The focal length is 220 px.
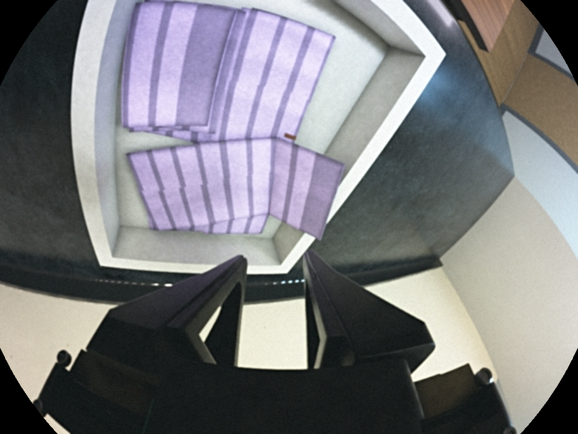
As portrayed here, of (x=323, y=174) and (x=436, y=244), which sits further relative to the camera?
(x=436, y=244)

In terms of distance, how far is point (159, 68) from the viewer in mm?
122

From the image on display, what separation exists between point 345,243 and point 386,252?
21.8cm

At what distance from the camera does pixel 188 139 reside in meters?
0.191

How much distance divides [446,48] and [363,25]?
148mm

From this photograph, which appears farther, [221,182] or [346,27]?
[221,182]

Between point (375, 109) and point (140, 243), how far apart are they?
31.8 centimetres

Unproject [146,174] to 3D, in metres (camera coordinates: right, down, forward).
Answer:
(-0.151, -0.045, 0.195)

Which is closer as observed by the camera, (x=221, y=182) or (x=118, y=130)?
(x=118, y=130)

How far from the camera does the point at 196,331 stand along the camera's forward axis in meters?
0.045

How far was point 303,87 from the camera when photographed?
183mm

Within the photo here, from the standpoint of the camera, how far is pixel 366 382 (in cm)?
2.7

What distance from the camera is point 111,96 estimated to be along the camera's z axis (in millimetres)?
118

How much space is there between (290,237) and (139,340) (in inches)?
10.90

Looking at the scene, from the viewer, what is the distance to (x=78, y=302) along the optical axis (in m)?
0.262

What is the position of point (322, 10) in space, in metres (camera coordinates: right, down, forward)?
(0.030, -0.186, 0.133)

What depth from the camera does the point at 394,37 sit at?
0.141 m
